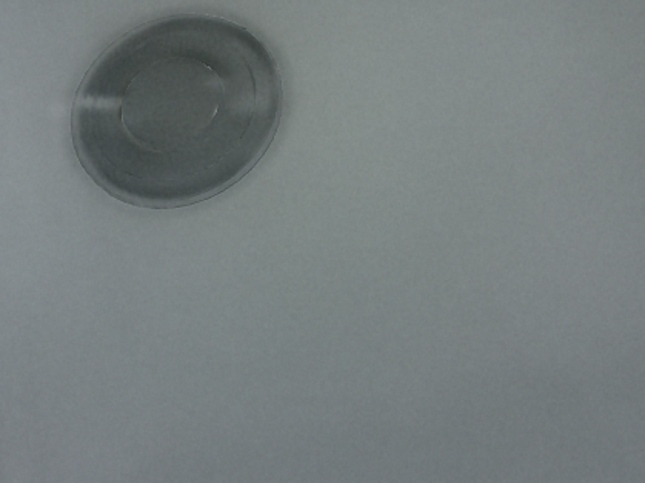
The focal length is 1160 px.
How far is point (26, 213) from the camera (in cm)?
35.3
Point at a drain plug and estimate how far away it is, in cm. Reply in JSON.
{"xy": [190, 96], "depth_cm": 35.9}
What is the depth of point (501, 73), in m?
0.35
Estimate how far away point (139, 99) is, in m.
0.36
